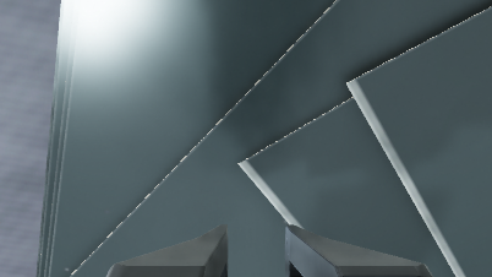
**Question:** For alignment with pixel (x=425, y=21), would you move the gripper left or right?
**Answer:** Right

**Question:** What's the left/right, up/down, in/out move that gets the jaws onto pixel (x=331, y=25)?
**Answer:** 25 millimetres right, 70 millimetres up, 20 millimetres forward

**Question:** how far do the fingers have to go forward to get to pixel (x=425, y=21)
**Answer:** About 20 millimetres

